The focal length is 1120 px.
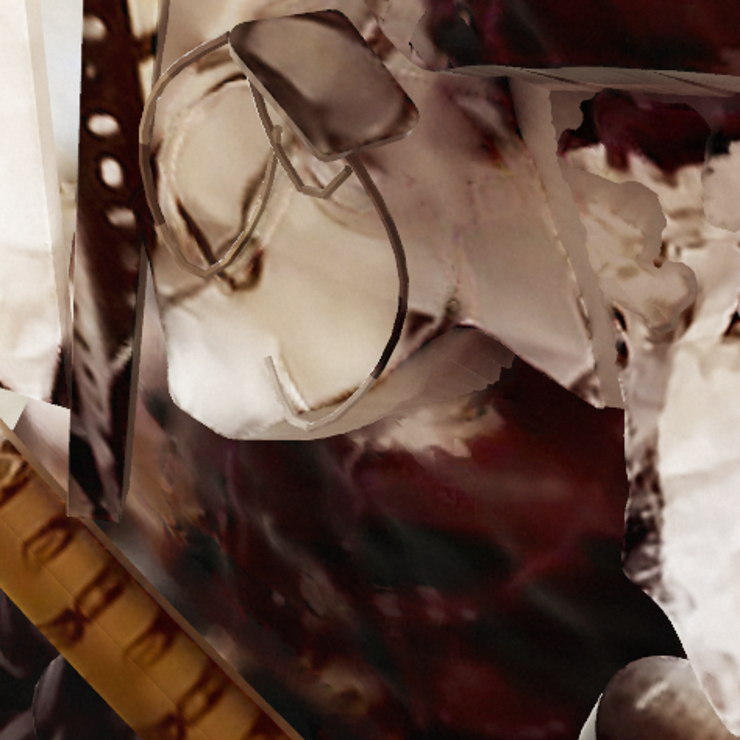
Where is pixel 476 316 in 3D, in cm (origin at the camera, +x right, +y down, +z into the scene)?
(4.9, -2.5, 52.2)

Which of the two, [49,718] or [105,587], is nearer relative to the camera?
[105,587]

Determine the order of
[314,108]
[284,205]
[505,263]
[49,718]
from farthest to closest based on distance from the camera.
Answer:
[49,718] > [505,263] > [284,205] > [314,108]

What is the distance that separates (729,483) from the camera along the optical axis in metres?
0.535

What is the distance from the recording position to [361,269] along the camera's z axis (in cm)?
49.9

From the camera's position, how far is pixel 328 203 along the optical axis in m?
0.487

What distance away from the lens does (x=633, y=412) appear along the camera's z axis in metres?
0.564

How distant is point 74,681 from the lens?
0.719 m

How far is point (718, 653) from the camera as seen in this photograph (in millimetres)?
529

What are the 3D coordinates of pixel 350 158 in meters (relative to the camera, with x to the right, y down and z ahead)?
(-0.007, -0.080, 0.426)

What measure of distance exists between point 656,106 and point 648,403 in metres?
0.151

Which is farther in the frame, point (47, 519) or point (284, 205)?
point (47, 519)

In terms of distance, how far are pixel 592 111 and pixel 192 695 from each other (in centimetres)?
38.3

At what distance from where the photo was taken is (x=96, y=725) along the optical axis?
71.1 centimetres

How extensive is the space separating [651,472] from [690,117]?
182 mm

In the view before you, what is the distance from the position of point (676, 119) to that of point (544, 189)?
10.5 centimetres

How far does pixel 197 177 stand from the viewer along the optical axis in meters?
0.483
